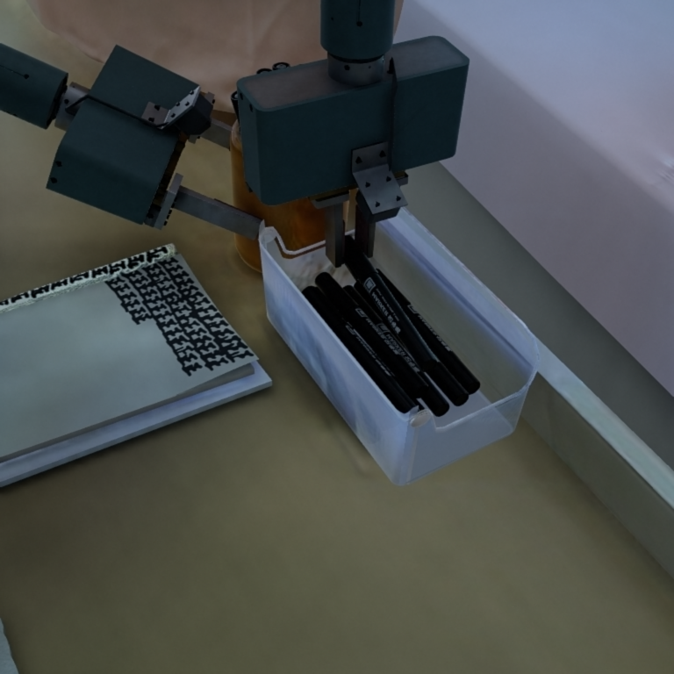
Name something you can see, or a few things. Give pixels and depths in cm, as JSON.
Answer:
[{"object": "black cylinder", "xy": [356, 260], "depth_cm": 72.4}, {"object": "black marker", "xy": [424, 357], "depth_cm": 65.9}, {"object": "white notebook", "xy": [118, 372], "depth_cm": 69.2}, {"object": "white plastic box", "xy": [505, 376], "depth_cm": 66.5}]

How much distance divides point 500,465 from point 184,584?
221 mm

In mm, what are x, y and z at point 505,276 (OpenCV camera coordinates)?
(295, -105, 1709)

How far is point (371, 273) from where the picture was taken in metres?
0.714

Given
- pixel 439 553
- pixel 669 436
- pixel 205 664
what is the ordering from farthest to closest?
pixel 669 436 > pixel 439 553 > pixel 205 664

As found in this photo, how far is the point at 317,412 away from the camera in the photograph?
68.7 centimetres

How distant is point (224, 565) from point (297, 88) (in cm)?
30.2

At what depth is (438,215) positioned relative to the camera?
186.7 centimetres

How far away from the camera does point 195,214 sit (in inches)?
29.20

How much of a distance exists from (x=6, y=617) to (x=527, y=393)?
359 mm

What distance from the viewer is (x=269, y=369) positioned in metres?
0.716

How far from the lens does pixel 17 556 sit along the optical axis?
23.63 inches

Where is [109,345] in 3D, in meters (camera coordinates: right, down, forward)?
(-0.166, 0.006, 0.712)

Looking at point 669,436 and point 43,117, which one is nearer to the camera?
point 43,117

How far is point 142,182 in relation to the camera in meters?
0.700

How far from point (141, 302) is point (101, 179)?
0.099 metres

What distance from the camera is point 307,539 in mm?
611

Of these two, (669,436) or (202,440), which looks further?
(669,436)
